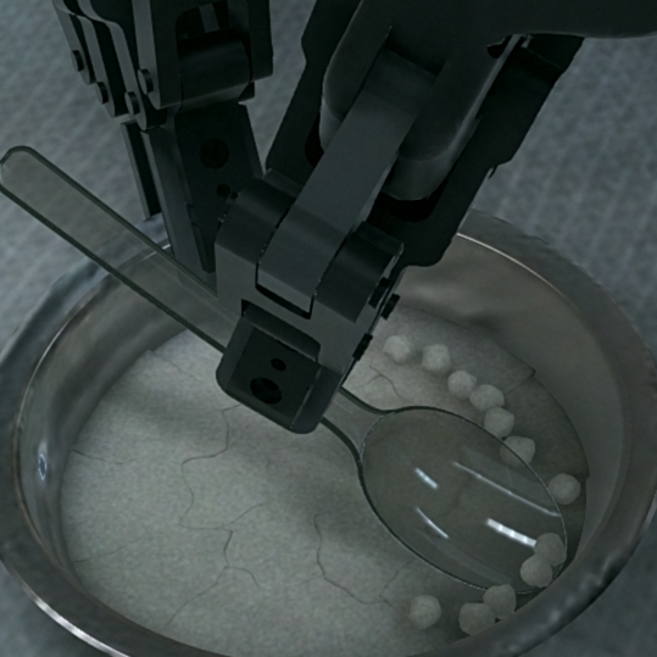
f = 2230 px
Q: how far away is point <17, 426> from the camera in this shot
Answer in a sentence.
A: In camera coordinates, point <17, 426> has a depth of 17.4 inches.
Q: Along the viewing direction, how far away is point <167, 356>? Answer in a sentence.
A: Point <167, 356> lies at roughly 19.0 inches from the camera.
Q: Which is nearer in depth, point <545, 40> or point <3, 572>? Answer in a sentence.
A: Comparing point <545, 40> with point <3, 572>, the nearer to the camera is point <545, 40>.
Q: Could you tell me how far apart point <82, 16> and the steel bowl near <74, 354> really are? Answer in a sentence.
A: The direct distance between point <82, 16> and the steel bowl near <74, 354> works out to 2.8 inches.
Q: Guess how far the steel bowl near <74, 354> is from the lens. Answer in a sentence.
A: Measured from the camera, the steel bowl near <74, 354> is 18.4 inches away.
